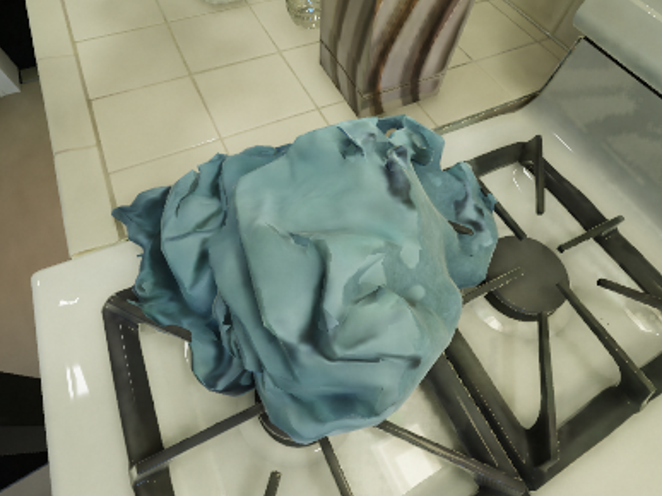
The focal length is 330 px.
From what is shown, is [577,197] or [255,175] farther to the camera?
[577,197]

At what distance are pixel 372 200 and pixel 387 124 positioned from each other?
0.403 ft

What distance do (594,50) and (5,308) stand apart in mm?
1676

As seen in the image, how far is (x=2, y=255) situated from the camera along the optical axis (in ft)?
4.19

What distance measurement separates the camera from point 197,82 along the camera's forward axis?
15.46 inches

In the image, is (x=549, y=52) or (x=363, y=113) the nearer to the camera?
(x=363, y=113)

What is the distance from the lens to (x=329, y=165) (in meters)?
0.24

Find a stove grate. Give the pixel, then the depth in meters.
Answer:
(149, 450), 0.222 meters

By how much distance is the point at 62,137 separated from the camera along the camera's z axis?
34.4cm

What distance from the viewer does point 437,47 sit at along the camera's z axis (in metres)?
0.33

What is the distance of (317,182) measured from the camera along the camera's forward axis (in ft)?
0.79

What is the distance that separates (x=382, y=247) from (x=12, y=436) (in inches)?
29.75

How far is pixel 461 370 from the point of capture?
0.834 feet

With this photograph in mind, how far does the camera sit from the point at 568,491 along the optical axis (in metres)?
0.23

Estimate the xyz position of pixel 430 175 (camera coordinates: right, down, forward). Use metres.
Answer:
(0.095, -0.068, 0.312)

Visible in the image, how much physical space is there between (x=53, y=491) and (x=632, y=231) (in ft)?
1.73

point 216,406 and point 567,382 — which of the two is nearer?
point 216,406

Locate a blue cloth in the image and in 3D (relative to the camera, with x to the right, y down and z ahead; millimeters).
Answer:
[305, 250], at (-14, 2, 194)

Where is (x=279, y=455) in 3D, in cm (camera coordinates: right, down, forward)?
(-3.6, 15.0, 24.2)
